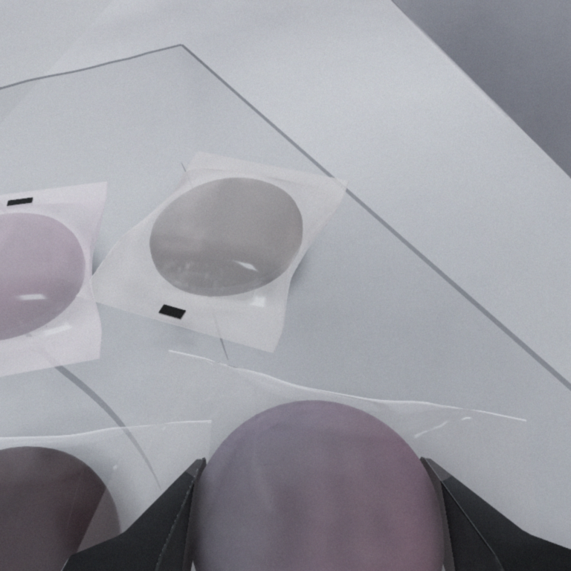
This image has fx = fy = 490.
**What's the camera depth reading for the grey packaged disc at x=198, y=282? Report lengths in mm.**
140 millimetres

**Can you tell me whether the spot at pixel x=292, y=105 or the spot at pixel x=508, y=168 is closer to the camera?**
the spot at pixel x=508, y=168

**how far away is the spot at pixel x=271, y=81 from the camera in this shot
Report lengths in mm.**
263 millimetres

